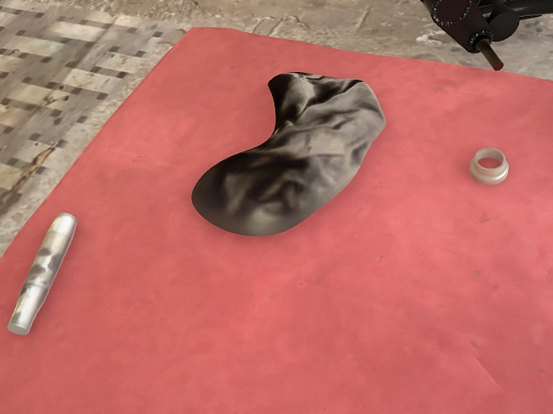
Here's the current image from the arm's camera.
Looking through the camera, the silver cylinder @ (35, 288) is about 61.5 cm away.
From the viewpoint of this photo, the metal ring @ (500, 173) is 61.3 cm away.
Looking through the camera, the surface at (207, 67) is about 81.6 cm away.
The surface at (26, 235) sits 69.2 cm from the camera.
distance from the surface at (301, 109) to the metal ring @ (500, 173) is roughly 21.6 cm
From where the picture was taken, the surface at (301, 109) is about 67.0 cm away.
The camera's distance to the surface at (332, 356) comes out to 54.0 cm.
